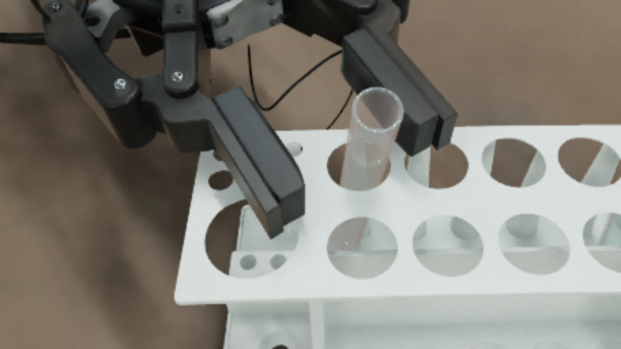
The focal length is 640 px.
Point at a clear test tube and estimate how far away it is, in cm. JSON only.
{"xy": [369, 112], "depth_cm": 19.7}
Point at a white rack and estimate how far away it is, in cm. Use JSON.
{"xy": [316, 296], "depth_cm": 19.8}
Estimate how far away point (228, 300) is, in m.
0.20
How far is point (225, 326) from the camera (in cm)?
29.2
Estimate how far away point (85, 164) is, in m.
0.36
